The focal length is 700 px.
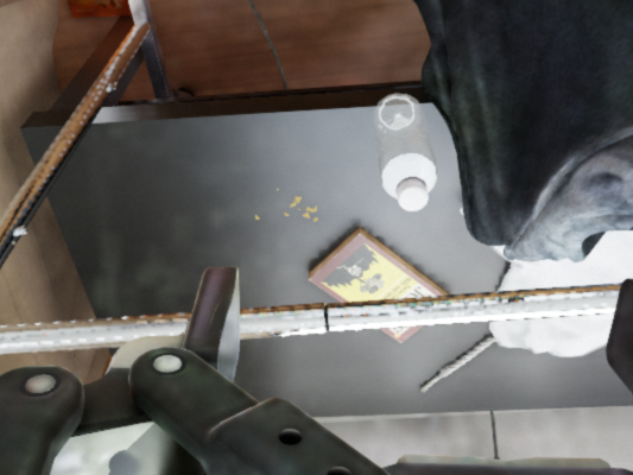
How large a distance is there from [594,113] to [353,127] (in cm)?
32.9

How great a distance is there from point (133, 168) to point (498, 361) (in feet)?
2.044

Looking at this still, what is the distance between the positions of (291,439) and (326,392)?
108.3 centimetres

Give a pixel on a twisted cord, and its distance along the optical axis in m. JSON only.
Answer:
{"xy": [473, 352], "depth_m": 1.078}

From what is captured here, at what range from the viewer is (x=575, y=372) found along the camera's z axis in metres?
1.111

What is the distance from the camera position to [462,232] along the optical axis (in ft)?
3.156

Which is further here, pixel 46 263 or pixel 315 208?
pixel 46 263

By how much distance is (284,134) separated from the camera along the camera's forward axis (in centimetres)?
88.1

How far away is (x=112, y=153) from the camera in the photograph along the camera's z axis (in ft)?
2.950

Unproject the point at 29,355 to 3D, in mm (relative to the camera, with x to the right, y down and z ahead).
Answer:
(-460, 189, 1113)

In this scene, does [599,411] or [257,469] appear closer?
[257,469]

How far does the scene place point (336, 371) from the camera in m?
1.119

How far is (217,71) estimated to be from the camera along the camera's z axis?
1.310m

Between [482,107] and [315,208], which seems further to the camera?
[315,208]

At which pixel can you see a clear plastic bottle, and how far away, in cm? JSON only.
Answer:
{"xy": [404, 156], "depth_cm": 71.8}

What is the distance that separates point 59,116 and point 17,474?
884 millimetres

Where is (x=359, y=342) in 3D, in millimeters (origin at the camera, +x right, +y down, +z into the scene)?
(66, 162, 1082)

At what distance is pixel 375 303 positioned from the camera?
19.75 inches

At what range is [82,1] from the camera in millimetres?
1212
